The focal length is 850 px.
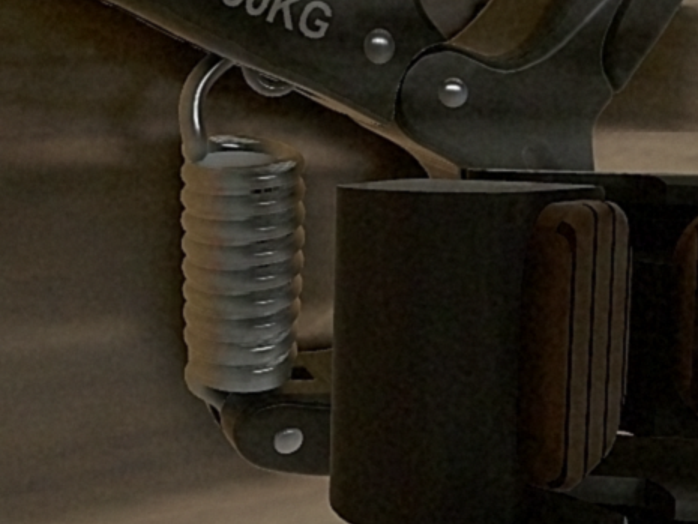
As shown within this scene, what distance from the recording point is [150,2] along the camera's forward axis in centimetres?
8.8

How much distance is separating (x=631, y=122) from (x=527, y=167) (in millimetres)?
42

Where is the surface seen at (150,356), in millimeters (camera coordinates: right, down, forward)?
(-28, 13, 120)

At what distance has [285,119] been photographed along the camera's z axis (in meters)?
0.12

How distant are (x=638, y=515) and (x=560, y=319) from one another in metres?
0.03

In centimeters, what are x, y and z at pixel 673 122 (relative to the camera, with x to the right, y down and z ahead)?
(5.7, -2.5, 15.2)

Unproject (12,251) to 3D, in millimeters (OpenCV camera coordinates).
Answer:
(-43, -1, 107)

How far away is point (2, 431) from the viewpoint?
0.11m

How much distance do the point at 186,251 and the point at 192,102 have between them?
0.061 feet

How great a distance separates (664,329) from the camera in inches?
2.68

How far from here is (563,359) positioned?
1.95 inches

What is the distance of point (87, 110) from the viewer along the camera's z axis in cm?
10.6

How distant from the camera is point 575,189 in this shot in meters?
0.06

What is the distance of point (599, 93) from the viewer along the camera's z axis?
0.12 metres

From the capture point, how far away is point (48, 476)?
11.8 cm

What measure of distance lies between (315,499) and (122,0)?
85 mm
